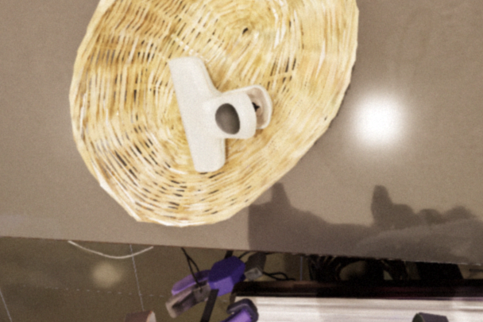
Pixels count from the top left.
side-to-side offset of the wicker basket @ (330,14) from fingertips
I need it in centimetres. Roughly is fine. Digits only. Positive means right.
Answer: 4
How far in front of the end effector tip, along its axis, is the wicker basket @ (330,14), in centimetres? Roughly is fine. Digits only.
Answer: 21
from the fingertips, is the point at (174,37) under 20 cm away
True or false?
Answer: false
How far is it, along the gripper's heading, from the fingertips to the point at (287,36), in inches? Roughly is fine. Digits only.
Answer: 10
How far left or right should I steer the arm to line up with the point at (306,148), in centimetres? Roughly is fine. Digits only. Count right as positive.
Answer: 3
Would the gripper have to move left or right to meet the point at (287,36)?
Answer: right
